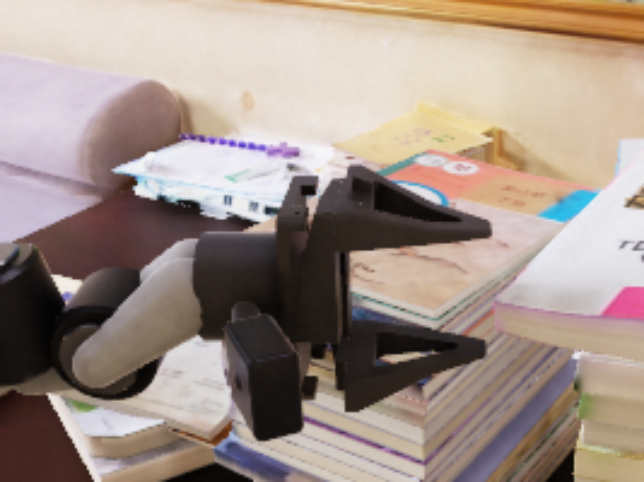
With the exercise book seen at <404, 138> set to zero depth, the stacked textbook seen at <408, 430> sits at -655 millimeters.
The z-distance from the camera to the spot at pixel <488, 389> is 729 millimeters.
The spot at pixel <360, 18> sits 1435 millimeters from the camera.
